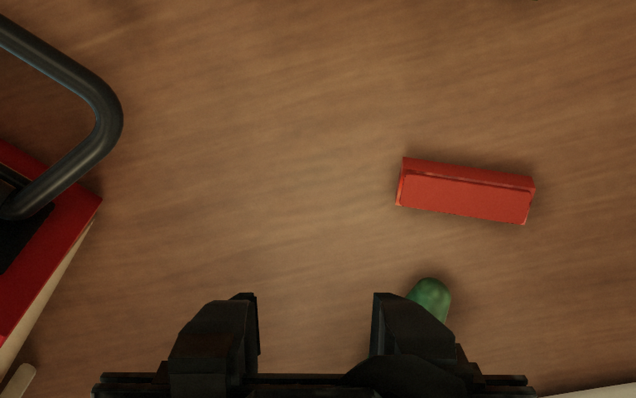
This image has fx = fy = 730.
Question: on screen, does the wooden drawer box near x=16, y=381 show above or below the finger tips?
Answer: below

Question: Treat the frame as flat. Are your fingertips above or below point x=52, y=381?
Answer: above

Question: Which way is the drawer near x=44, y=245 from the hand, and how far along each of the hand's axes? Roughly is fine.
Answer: left: 4 in; up: 1 in; forward: 2 in

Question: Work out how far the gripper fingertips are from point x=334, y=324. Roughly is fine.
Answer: 4 in

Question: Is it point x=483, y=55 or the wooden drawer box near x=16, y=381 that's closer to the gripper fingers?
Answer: point x=483, y=55

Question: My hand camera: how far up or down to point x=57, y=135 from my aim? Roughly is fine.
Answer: up: 2 in

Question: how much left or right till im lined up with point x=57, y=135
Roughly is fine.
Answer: left: 4 in

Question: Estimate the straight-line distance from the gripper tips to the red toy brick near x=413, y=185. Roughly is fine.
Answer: 3 in

